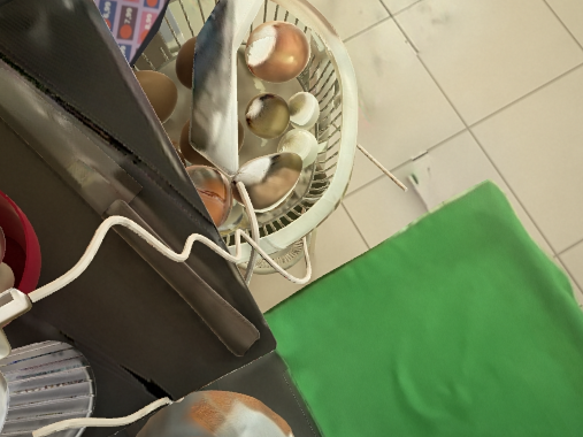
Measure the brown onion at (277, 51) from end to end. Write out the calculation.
Physical size: about 7.3 cm
Edges: (244, 51), (310, 51)
Size in the image = 310 - 244 = 66 px
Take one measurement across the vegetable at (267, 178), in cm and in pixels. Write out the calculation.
Physical size: about 5.2 cm
Edges: (250, 161), (286, 196)
Size in the image = sqrt((286 - 250)^2 + (196 - 161)^2) = 50 px
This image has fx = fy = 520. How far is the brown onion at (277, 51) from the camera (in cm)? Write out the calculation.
Distance = focal length * physical size / size in the image = 520 * 7.3 / 66 = 57.5 cm
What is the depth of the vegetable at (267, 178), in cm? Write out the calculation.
Distance = focal length * physical size / size in the image = 520 * 5.2 / 50 = 54.1 cm
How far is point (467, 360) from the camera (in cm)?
64.0
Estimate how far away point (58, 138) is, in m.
0.457
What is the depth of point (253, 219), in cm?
50.5
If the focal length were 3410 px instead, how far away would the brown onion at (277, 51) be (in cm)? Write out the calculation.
Distance = focal length * physical size / size in the image = 3410 * 7.3 / 66 = 377.2 cm
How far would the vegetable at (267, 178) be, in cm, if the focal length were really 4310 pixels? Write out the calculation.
Distance = focal length * physical size / size in the image = 4310 * 5.2 / 50 = 448.2 cm
